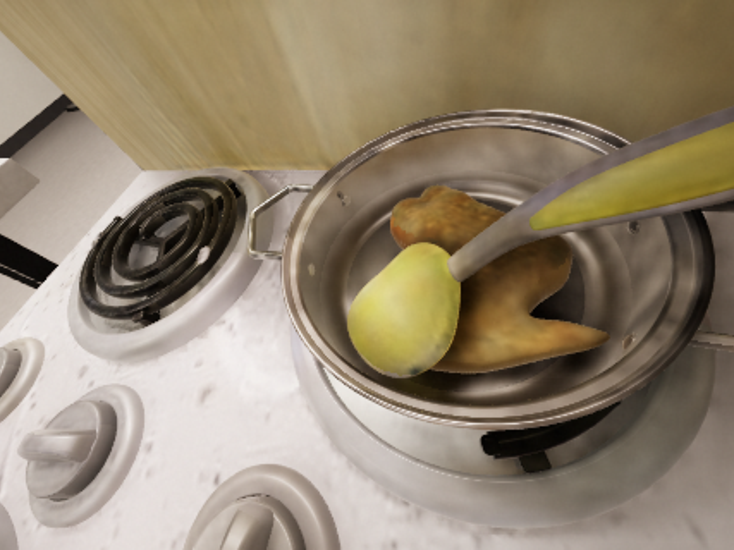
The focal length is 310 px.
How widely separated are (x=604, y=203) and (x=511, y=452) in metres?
0.062

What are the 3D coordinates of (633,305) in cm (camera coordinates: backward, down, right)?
(-8.2, 0.7, 6.5)

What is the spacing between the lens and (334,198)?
109 millimetres

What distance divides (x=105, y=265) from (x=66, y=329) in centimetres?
4.9

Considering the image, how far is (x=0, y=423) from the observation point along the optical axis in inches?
5.59

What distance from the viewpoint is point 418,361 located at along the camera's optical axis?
7.8 cm

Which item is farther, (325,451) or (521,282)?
(325,451)

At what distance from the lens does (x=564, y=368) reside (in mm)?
85

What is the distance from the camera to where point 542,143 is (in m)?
0.099

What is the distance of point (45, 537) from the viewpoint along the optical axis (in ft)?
0.354

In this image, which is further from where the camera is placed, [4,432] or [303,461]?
[4,432]

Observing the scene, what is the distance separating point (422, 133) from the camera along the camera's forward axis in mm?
109

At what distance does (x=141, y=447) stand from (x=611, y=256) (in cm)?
18.2

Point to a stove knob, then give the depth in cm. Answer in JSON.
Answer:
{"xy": [86, 444], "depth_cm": 11.0}

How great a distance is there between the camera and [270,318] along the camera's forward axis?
13.9 centimetres

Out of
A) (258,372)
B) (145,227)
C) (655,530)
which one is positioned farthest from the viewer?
(145,227)

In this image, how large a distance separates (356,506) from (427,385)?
4.5 cm

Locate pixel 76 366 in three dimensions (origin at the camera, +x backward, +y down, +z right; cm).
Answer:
(-15.1, 5.0, -15.8)
